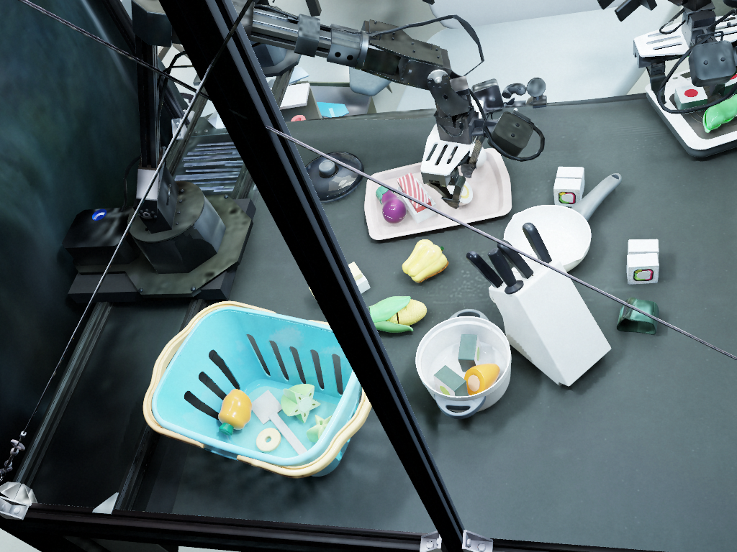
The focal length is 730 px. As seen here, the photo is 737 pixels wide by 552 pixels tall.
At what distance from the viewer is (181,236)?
1.074 meters

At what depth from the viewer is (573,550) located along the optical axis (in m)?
0.762

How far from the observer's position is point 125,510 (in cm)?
92.5

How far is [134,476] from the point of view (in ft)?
3.125

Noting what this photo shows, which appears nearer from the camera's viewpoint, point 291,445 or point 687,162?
point 291,445

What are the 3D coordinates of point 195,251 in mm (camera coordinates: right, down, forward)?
(-260, -36, 1103)

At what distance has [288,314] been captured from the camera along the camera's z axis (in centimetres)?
108.1

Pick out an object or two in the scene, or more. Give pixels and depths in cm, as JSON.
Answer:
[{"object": "yellow toy bell pepper", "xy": [420, 266], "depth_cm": 102.7}, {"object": "teal basket", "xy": [225, 336], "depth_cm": 96.6}, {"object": "toy spatula", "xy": [270, 411], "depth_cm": 97.8}]

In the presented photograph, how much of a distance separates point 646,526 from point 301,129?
2.903 ft

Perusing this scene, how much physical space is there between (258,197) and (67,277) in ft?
1.134

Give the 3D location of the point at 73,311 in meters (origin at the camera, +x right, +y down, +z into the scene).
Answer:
(-0.489, 0.059, 1.215)

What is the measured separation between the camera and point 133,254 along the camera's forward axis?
115.9 centimetres

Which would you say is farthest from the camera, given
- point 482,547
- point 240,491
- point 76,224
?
point 76,224

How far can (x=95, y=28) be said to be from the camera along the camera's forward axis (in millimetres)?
1188

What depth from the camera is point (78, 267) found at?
1187 mm

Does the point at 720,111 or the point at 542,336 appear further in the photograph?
the point at 720,111

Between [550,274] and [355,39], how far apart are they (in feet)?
1.208

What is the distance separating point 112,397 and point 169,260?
0.710 feet
